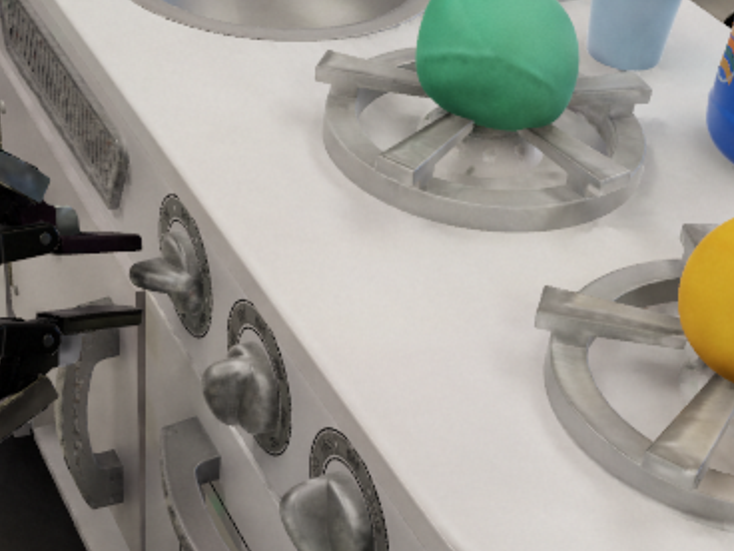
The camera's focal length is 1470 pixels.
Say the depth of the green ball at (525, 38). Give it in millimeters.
548
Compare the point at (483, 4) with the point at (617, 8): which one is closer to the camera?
point at (483, 4)
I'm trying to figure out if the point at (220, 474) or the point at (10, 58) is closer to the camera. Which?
point at (220, 474)
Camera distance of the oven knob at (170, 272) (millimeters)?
581
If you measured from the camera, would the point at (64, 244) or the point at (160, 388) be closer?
point at (64, 244)
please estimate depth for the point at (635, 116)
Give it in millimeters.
608
